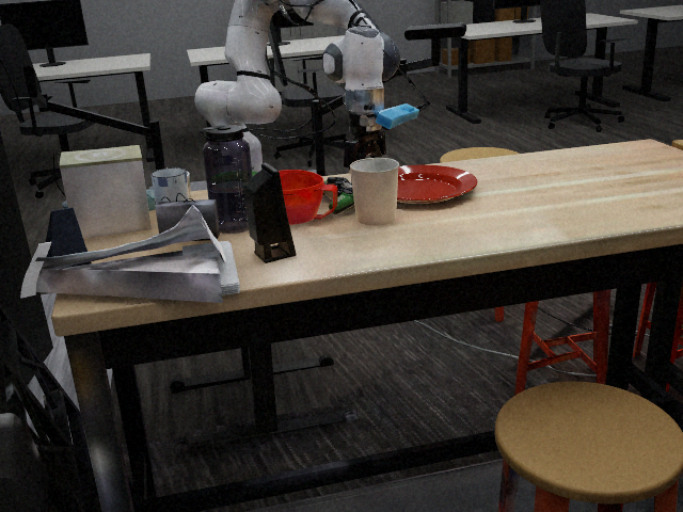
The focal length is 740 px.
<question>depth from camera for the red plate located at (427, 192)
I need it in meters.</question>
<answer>1.66 meters.</answer>
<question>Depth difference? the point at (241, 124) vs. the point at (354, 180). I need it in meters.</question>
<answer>0.60 meters.</answer>
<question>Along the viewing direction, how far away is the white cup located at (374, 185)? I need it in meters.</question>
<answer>1.45 meters.</answer>
